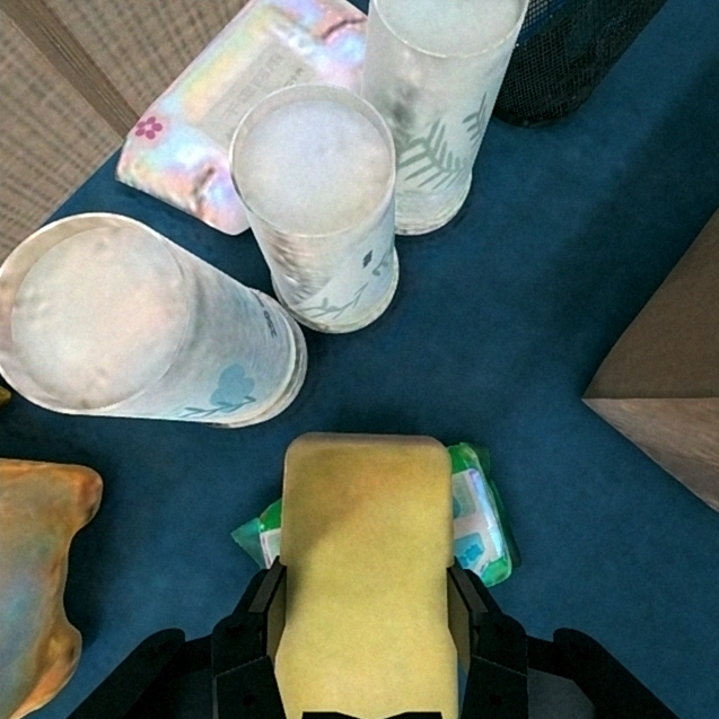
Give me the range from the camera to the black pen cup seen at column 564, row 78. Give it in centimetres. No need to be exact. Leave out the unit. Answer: 16
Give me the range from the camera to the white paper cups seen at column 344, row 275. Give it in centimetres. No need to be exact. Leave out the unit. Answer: 12
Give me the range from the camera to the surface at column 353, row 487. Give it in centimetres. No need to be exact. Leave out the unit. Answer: 12
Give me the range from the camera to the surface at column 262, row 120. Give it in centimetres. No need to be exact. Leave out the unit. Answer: 10
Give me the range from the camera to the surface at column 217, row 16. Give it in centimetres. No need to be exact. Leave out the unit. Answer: 67
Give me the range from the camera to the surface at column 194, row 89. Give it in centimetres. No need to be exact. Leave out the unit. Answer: 17
